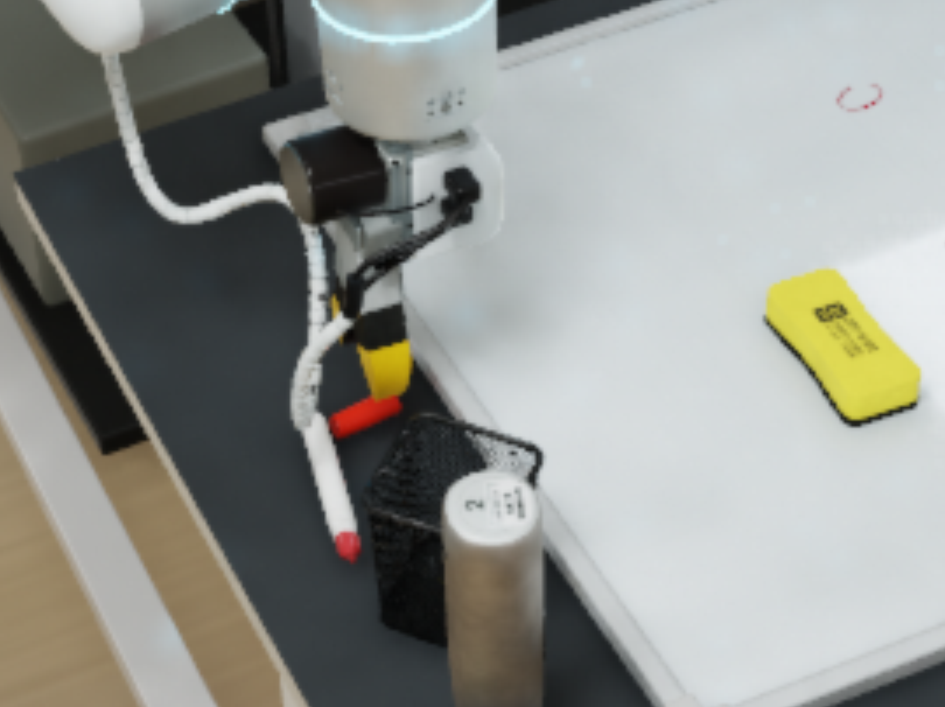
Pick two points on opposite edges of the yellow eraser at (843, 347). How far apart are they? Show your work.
Physical size ≈ 11.1 cm
Edge pixels: (791, 280), (895, 413)
Size in pixels = √((895 - 791)² + (413 - 280)²) = 169 px
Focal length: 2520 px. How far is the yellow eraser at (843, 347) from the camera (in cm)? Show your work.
Distance = focal length × physical size / size in pixels = 2520 × 11.1 / 169 = 165.5 cm
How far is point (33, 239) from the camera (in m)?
2.64
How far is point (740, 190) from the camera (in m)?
1.71
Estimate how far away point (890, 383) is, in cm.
152.3
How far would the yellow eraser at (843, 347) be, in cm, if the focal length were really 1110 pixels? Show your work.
Distance = focal length × physical size / size in pixels = 1110 × 11.1 / 169 = 72.9 cm
